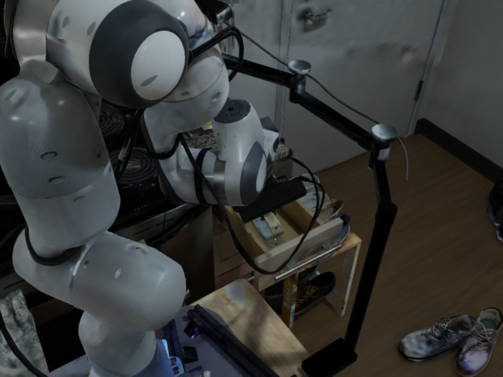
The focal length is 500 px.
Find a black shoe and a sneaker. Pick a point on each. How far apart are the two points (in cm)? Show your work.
Black shoe: at (325, 287), depth ≈ 190.7 cm
Sneaker: at (478, 347), depth ≈ 182.8 cm
Difference across the image ≈ 58.3 cm
Depth difference = 190.7 − 182.8 = 7.9 cm
Distance = √(difference across the image² + depth difference²) = √(58.3² + 7.9²) = 58.8 cm
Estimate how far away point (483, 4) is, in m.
2.358
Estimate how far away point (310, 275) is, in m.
2.017
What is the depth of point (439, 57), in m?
2.653
